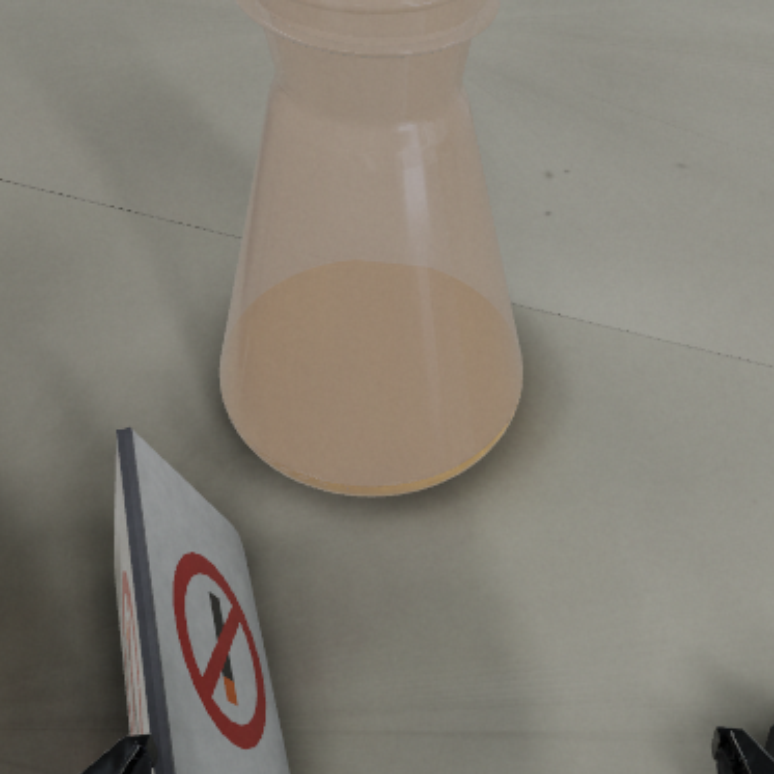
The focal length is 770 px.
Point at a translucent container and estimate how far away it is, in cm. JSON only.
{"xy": [351, 144], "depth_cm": 17.3}
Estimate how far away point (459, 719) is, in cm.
20.9
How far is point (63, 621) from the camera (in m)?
0.214
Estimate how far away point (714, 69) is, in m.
0.448
